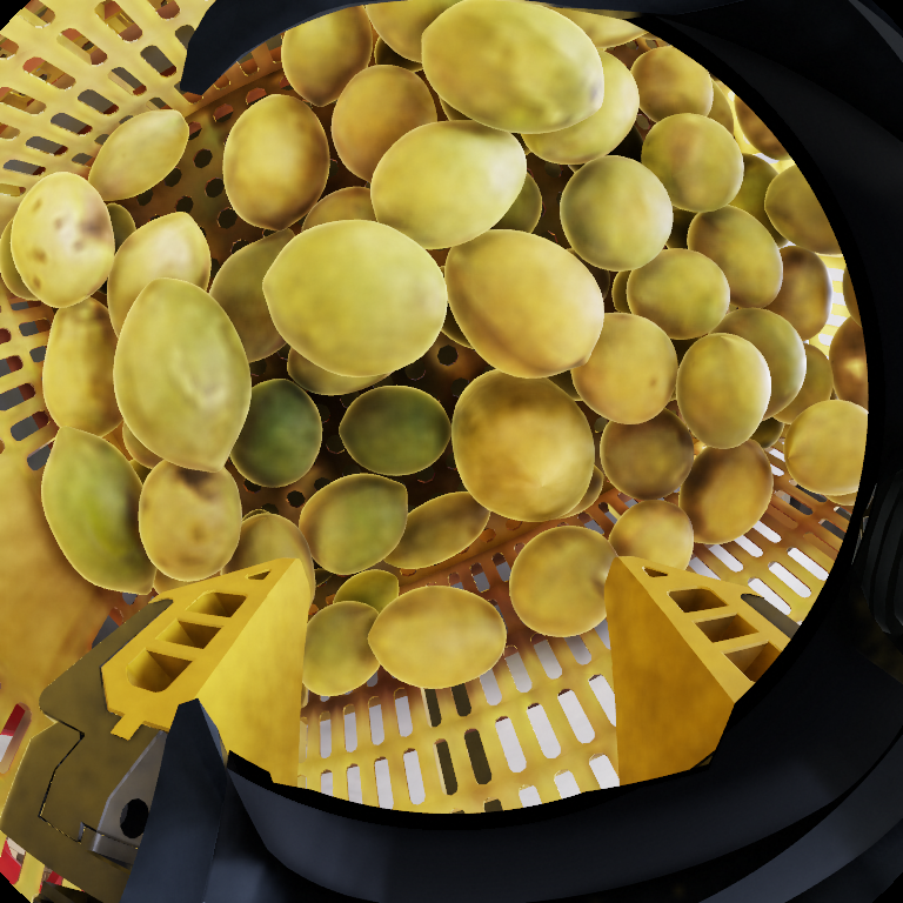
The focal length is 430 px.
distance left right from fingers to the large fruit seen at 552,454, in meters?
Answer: 0.039 meters right
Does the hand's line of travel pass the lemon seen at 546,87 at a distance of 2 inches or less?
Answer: no
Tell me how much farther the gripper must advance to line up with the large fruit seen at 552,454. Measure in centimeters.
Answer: about 7.3 centimeters
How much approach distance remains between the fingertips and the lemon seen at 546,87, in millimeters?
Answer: about 58 millimeters
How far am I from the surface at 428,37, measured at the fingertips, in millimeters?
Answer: about 160 millimeters
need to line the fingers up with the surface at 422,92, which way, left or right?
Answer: left
